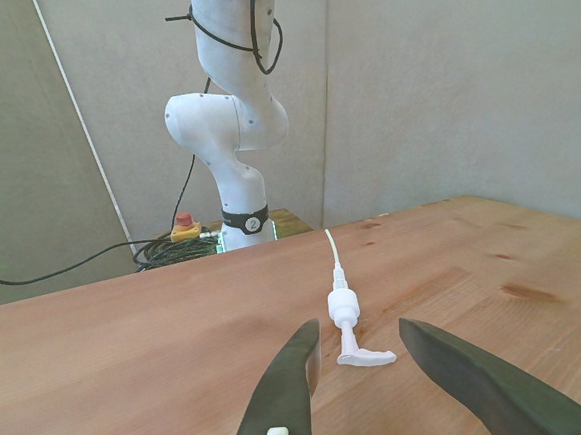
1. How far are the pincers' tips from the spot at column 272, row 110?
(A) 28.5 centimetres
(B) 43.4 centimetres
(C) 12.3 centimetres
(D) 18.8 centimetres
(B)
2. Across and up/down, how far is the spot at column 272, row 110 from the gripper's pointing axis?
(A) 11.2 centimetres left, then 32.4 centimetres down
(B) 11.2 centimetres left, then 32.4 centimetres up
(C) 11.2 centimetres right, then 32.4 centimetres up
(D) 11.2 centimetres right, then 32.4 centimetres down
(B)
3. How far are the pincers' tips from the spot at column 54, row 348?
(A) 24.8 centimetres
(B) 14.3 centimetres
(A)
